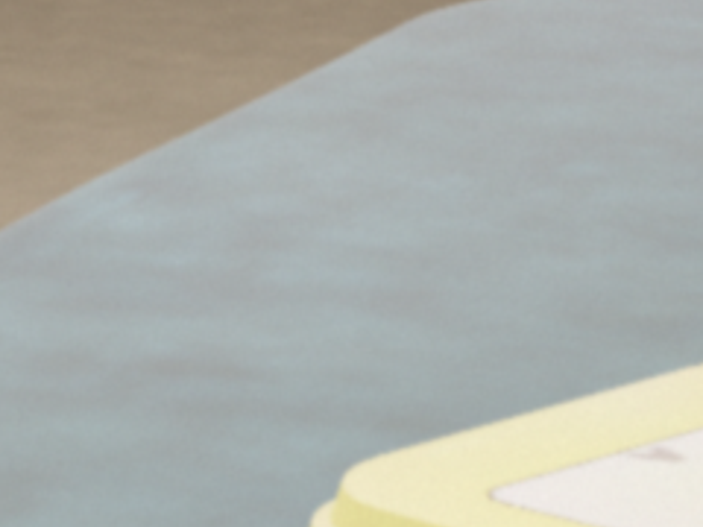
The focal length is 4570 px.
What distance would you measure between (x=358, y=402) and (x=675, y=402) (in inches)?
9.53

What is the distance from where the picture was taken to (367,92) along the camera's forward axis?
103.1 cm

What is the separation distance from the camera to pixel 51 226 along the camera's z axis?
36.26 inches

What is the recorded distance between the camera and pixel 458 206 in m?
0.926

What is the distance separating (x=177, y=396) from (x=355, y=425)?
0.124 feet

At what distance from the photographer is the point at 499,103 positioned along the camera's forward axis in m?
1.015

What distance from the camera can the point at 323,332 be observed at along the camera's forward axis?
2.748 feet

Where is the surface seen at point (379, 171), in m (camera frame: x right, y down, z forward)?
(0.006, -0.019, 0.957)

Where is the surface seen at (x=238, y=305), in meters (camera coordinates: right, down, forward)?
(-0.021, 0.008, 0.857)

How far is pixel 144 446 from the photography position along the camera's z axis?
0.772 meters

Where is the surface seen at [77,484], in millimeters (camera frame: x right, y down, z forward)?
(-45, 36, 752)

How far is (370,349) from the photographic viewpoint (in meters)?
0.825

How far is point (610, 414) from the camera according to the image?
0.549m

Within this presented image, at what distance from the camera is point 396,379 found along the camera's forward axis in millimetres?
806

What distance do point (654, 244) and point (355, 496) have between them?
382 millimetres
